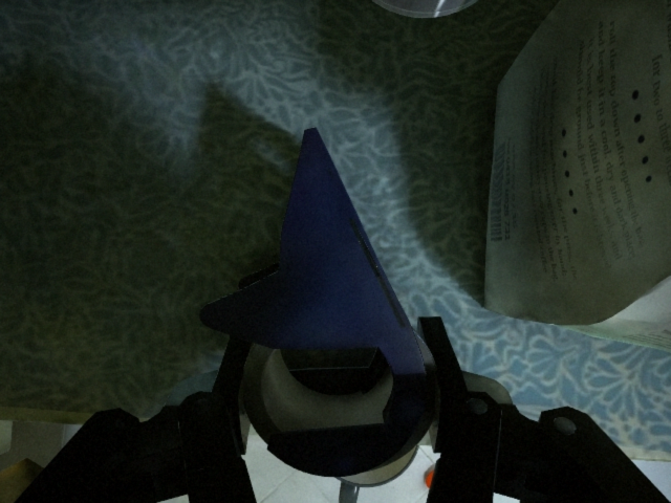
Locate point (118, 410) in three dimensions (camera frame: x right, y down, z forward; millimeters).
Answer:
(-51, 38, 122)

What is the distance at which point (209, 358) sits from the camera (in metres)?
0.197

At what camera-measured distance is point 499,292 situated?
0.179 meters

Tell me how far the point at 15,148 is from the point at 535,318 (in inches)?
7.89

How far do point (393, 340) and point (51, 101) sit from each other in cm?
16.6

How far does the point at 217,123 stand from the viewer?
0.662ft

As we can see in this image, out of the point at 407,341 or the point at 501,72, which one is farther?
the point at 501,72

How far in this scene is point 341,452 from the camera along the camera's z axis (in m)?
0.139

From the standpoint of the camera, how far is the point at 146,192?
0.659 feet

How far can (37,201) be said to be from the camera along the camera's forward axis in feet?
0.660

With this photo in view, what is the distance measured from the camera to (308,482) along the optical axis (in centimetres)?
54.8

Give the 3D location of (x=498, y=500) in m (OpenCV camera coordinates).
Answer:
(0.172, 0.263, 0.545)

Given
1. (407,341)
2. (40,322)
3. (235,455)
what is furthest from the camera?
(40,322)

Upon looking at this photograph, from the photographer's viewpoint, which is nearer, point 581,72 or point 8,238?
point 581,72

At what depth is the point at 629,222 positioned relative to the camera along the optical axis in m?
0.118

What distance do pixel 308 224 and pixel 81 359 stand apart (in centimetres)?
12.2

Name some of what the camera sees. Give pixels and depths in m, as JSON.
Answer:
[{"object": "dark blue holder", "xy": [269, 307], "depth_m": 0.134}]
